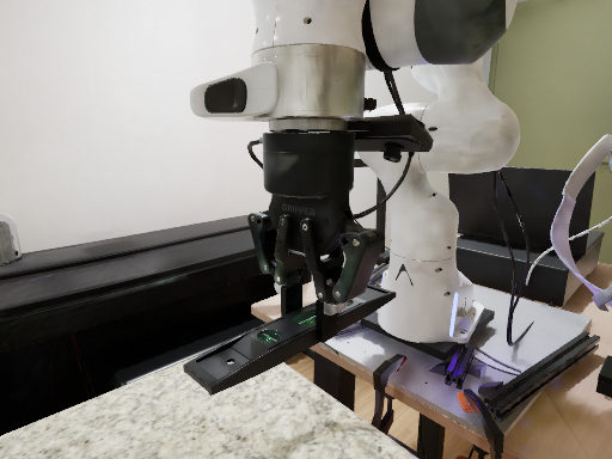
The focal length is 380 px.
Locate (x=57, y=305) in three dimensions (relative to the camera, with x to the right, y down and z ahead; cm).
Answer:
(-74.4, 22.8, 113.1)

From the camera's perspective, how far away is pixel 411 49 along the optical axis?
30.8 cm

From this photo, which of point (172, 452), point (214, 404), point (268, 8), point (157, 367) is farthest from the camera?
point (157, 367)

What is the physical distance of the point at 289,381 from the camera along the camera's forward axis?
54.4 centimetres

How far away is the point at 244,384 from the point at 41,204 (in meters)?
1.283

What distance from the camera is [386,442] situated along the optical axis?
43.4 cm

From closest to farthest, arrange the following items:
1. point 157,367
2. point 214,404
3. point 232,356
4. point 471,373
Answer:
point 232,356
point 214,404
point 471,373
point 157,367

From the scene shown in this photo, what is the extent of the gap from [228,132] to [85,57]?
0.647 m

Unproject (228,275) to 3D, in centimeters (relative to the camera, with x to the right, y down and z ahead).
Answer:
(-30.4, 18.2, 148.8)

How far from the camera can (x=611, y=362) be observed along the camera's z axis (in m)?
0.591

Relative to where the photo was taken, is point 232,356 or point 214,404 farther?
point 214,404

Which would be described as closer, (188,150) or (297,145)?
(297,145)

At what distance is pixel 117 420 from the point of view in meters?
0.476

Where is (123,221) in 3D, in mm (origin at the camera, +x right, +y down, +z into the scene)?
(-775, -33, 1604)

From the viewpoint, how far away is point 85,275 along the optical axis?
49.54 inches

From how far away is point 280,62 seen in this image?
0.256 m

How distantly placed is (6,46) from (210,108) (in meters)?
1.461

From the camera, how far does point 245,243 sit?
159.8cm

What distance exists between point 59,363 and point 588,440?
1681 millimetres

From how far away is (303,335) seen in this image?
0.311m

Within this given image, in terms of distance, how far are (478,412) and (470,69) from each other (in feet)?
1.584

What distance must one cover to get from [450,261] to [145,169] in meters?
1.400

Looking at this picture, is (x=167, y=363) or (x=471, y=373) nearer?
(x=471, y=373)
